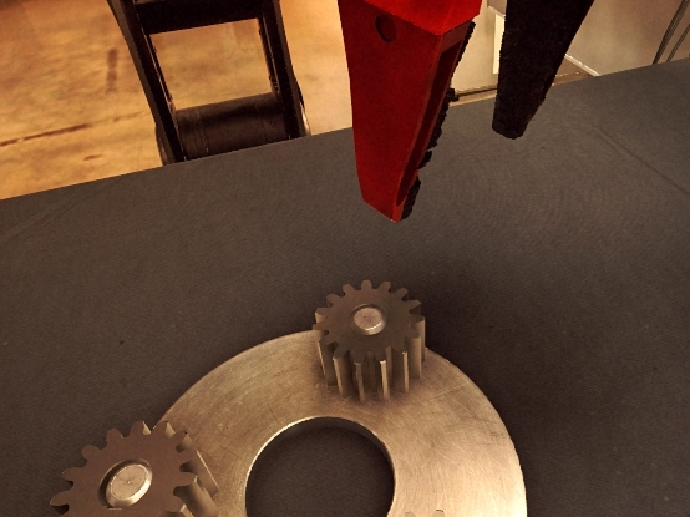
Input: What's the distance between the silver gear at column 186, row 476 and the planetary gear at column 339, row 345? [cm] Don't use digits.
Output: Six centimetres.
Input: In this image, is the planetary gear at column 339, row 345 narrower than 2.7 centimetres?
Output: No.
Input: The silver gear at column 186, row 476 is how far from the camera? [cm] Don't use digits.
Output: Sixteen centimetres.
